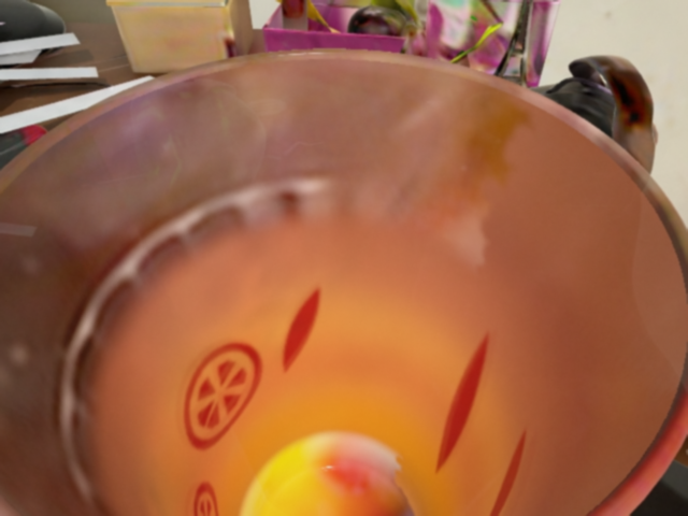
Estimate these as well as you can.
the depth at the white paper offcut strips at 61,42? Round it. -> 15 inches
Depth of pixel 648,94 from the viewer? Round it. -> 7 inches
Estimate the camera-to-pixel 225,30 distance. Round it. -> 15 inches
